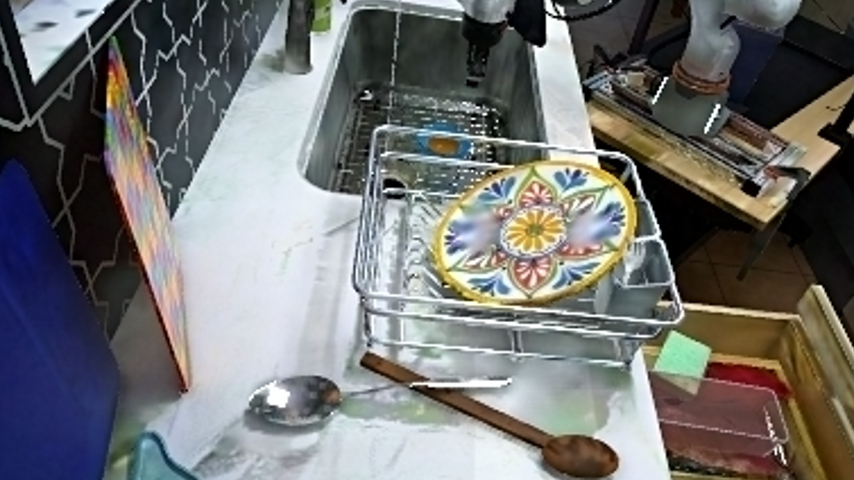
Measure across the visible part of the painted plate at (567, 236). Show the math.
Real size ≈ 26.3 cm
Edge pixels: (437, 266), (631, 201)
Size in pixels = √((631 − 437)² + (266 − 201)²) = 205 px
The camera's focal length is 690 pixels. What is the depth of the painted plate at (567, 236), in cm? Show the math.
Distance from the camera = focal length × real size ÷ size in pixels = 690 × 26.3 ÷ 205 = 88.5 cm
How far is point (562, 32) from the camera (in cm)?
157.9
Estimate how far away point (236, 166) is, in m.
1.058
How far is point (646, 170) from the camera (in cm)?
165.4
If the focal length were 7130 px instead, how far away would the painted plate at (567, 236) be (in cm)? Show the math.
Distance from the camera = focal length × real size ÷ size in pixels = 7130 × 26.3 ÷ 205 = 914.7 cm
